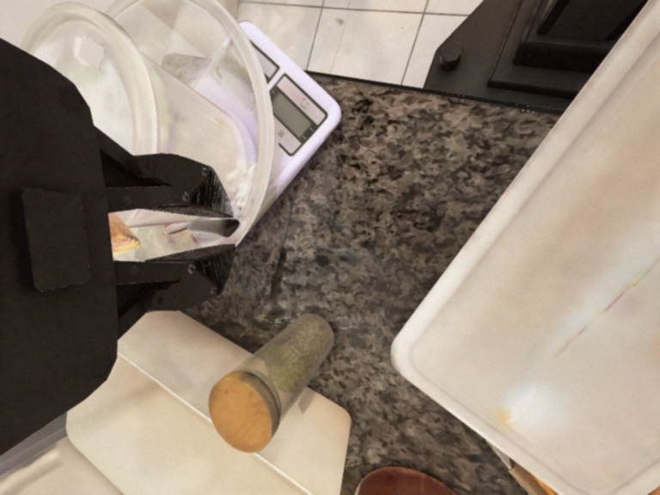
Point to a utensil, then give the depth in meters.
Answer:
(225, 229), 0.174 meters

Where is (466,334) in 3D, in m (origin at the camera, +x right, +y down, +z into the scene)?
(0.104, 0.066, 0.187)

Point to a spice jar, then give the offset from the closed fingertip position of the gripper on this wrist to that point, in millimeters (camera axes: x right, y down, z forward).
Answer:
[241,411], offset (21, 124, -29)

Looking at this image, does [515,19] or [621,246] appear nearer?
[621,246]

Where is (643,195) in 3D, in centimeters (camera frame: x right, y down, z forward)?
(18.6, -3.1, 14.6)

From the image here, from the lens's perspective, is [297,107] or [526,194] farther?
[297,107]

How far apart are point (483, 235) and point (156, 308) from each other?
7.89 inches

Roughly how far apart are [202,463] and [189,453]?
2.3cm

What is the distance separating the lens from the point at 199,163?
0.135 m

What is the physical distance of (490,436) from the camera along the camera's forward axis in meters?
0.190

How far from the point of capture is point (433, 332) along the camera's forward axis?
194 millimetres

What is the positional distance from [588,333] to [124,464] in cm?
48.2

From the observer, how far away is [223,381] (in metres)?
0.169

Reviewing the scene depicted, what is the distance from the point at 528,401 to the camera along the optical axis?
0.178 metres

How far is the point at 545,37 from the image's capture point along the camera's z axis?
1.789 feet

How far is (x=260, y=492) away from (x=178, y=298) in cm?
33.8

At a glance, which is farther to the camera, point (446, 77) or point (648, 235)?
point (446, 77)

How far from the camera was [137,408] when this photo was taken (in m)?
0.354

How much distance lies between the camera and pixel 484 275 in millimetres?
179
